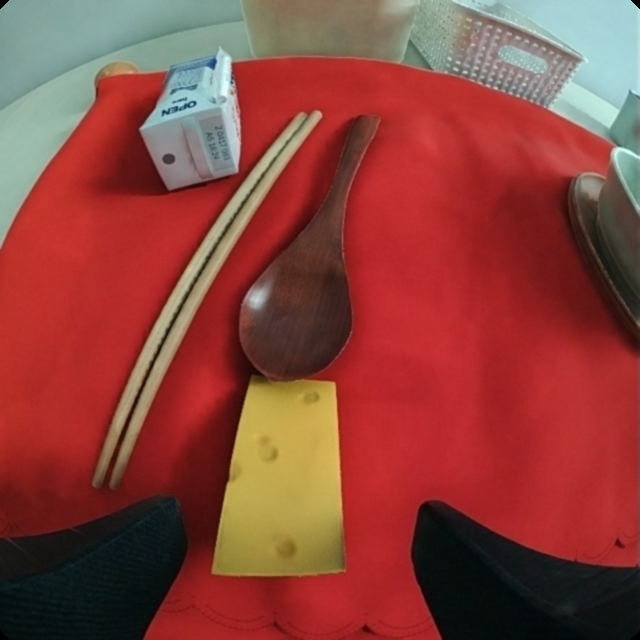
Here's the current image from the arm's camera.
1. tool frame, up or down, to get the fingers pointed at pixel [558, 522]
Down
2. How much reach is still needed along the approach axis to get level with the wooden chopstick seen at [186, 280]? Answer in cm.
5.4 centimetres
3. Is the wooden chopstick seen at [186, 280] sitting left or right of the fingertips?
Left
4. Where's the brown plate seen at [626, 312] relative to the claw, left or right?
Right
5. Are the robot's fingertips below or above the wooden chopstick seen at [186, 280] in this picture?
Below
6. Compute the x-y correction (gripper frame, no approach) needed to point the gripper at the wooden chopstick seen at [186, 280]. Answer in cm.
Left 5.2 centimetres; up 7.7 centimetres
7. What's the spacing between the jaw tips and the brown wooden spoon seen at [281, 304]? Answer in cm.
8.5 centimetres
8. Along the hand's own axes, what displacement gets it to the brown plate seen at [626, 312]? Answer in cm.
Right 18.3 centimetres; up 6.4 centimetres; forward 4.3 centimetres
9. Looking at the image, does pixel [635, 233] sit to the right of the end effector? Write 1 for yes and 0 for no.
1
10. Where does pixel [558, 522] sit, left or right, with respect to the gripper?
Right
